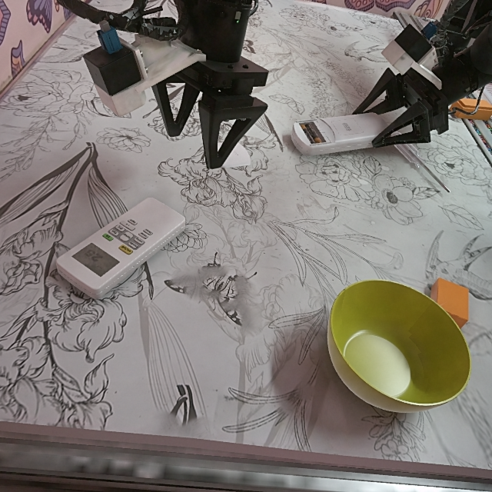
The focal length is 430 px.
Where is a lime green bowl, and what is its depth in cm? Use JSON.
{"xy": [391, 333], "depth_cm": 38.6}
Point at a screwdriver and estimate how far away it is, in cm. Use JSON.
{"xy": [416, 156], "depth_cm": 60.5}
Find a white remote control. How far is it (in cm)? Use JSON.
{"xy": [124, 250], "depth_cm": 38.9}
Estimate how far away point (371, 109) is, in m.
0.638
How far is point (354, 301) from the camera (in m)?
0.375
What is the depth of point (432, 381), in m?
0.349
